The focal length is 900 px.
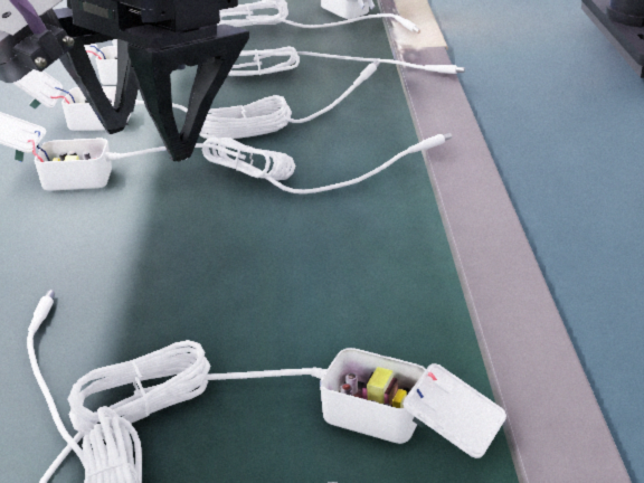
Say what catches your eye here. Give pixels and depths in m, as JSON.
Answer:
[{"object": "white adapter", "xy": [378, 386], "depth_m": 0.447}]

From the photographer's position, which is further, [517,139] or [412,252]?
[517,139]

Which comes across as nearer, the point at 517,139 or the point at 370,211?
the point at 370,211

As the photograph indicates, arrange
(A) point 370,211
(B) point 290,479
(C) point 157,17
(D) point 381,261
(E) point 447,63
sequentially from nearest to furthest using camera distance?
(B) point 290,479 → (C) point 157,17 → (D) point 381,261 → (A) point 370,211 → (E) point 447,63

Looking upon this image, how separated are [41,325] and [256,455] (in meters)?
0.171

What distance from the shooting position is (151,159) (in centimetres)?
70.2

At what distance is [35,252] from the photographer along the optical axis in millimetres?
600

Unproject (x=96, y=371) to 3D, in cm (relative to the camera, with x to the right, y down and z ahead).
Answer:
(-11.3, 6.6, 45.9)

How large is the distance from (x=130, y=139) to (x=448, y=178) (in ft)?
0.869

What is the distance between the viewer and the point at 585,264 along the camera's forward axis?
565mm

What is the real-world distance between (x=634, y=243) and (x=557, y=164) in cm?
11.2

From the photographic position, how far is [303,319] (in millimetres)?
528

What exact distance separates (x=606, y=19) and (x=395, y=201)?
33.7 centimetres

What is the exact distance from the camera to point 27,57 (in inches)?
17.45

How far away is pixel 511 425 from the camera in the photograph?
435 millimetres

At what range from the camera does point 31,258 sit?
593mm

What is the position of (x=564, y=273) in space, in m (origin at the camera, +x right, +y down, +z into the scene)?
(0.152, 0.020, 0.558)

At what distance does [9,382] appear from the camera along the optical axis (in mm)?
493
